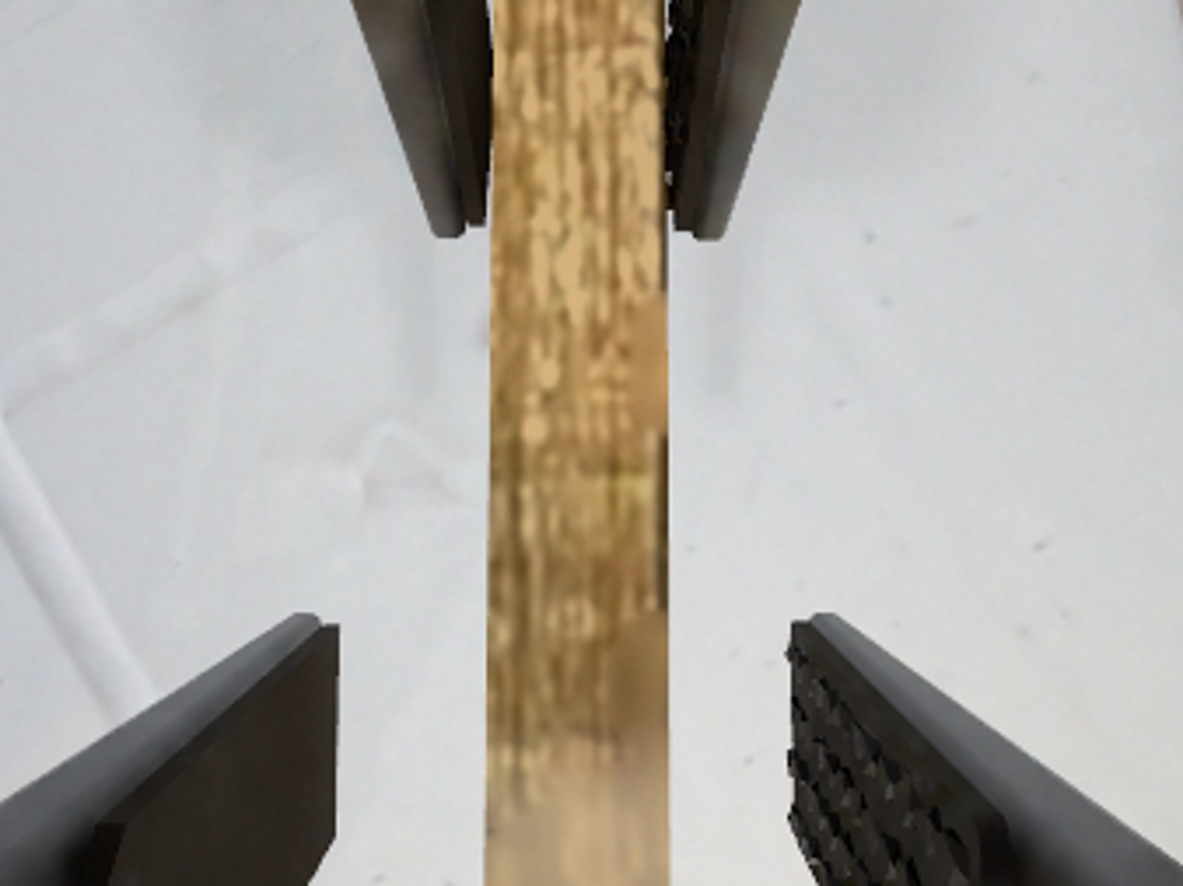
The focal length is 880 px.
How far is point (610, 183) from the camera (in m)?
0.11
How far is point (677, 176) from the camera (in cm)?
10.0
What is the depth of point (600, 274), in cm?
10.9
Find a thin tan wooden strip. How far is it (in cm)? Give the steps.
Pixel: (603, 330)
Endpoints: (490, 400), (667, 400)
Apparent size = 667 - 490 = 177 px
True size ≈ 2.2 cm
Distance = focal length · true size / apparent size = 880 · 2.2 / 177 = 10.9 cm
